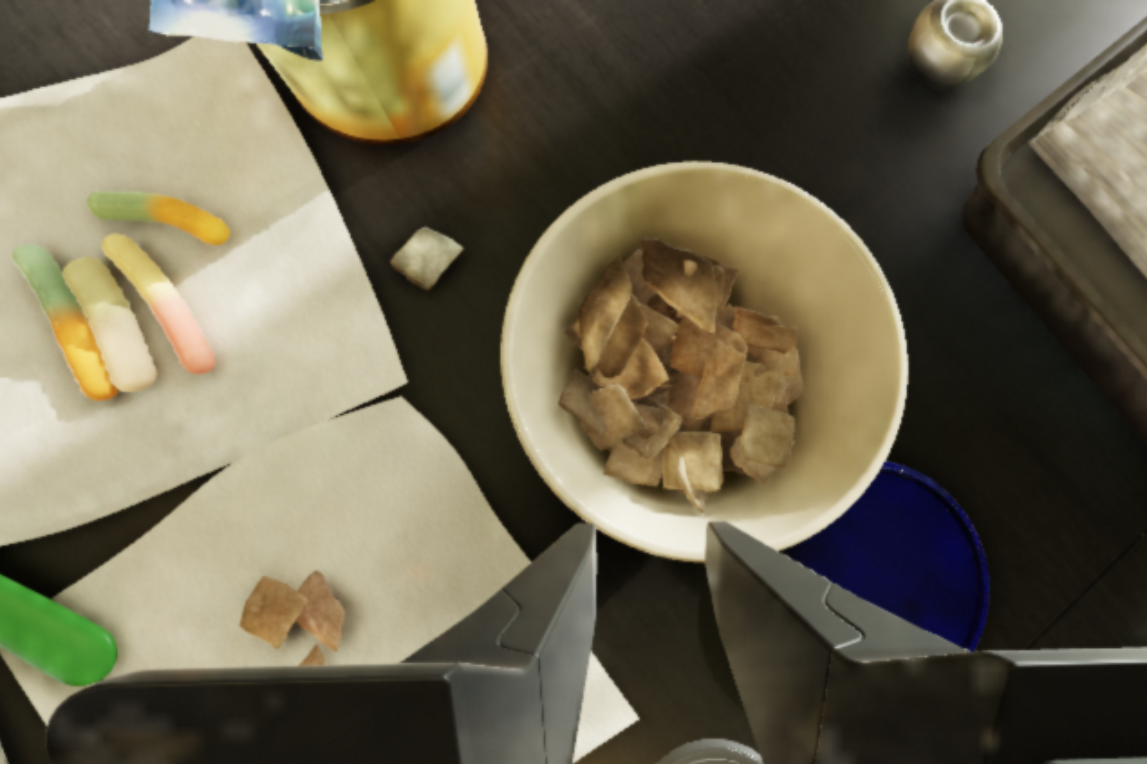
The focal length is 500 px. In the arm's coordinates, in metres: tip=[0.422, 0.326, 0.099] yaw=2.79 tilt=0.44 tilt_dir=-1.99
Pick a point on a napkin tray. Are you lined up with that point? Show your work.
Napkin tray: pixel (1066, 286)
Where the gripper would land: (642, 537)
Error right in the picture ≈ 0.162 m
Error up in the picture ≈ 0.086 m
Picture right, in the arm's axes = (cos(yaw), sin(yaw)) = (cos(2.79), sin(2.79)) = (-0.939, 0.344)
Picture up, in the arm's axes = (-sin(yaw), cos(yaw)) = (-0.344, -0.939)
Move = error right × picture right + error up × picture up = 0.162 × (-0.939, 0.344) + 0.086 × (-0.344, -0.939) = (-0.182, -0.025) m
Target = tip + move = (0.422, 0.326) + (-0.182, -0.025) = (0.240, 0.301) m
Distance to move = √((-0.182)² + (-0.025)²) = 0.184 m
Lined up (within 0.02 m)? 0.184 ≥ 0.02, so no
